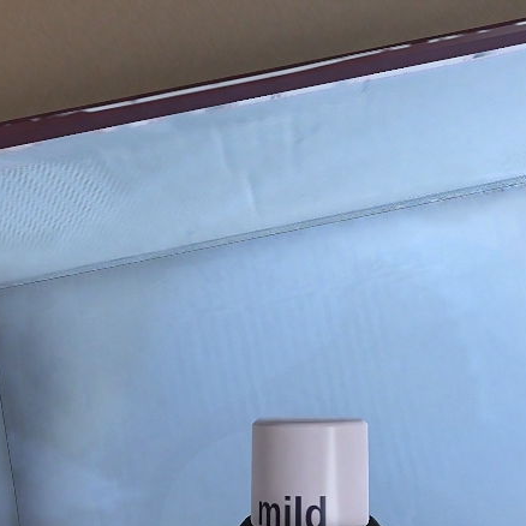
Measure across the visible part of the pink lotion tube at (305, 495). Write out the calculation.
Actual span ≈ 1.9 cm
Endpoints: (250, 495), (368, 495)
Span in pixels = 368 - 250 = 118 px
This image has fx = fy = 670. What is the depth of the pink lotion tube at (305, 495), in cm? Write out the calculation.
Depth = focal length × actual span / span in pixels = 670 × 1.9 / 118 = 10.8 cm
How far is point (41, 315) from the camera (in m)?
0.221
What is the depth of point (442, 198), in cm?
22.9
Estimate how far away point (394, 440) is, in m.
0.213
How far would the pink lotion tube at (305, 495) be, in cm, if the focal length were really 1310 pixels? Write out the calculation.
Depth = focal length × actual span / span in pixels = 1310 × 1.9 / 118 = 21.1 cm
